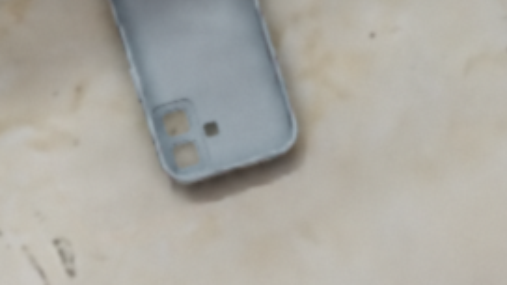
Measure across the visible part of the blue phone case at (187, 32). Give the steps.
True size ≈ 7.6 cm
Opposite edges: (125, 52), (260, 10)
Apparent size = √((260 − 125)² + (52 − 10)²) = 141 px
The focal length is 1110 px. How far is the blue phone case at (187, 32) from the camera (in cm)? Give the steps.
Depth = focal length × true size ÷ apparent size = 1110 × 7.6 ÷ 141 = 59.8 cm
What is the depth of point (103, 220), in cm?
58.3
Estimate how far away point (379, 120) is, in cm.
59.3
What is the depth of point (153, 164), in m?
0.585
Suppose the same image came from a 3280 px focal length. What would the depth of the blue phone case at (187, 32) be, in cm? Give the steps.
Depth = focal length × true size ÷ apparent size = 3280 × 7.6 ÷ 141 = 176.8 cm
